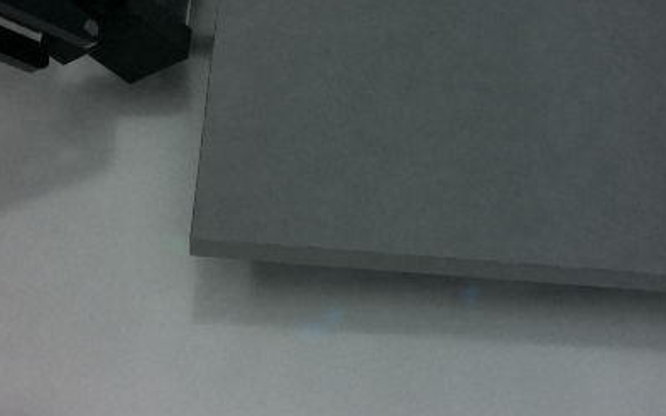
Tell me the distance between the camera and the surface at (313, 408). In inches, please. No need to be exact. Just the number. 9
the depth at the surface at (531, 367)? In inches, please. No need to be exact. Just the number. 9
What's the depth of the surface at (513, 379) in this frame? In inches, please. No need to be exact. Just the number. 9
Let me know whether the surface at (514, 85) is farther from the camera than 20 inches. nope
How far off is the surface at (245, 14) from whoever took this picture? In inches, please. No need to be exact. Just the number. 10
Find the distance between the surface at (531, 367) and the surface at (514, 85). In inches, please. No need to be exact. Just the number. 2
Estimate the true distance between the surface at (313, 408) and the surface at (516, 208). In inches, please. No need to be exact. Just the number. 2
